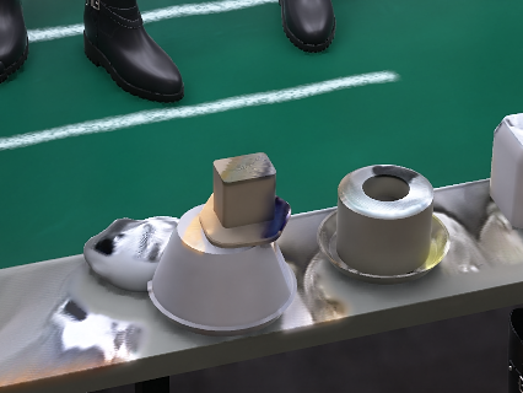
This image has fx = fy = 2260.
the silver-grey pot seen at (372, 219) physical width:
0.6 ft
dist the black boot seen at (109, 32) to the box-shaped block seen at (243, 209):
2.2 ft
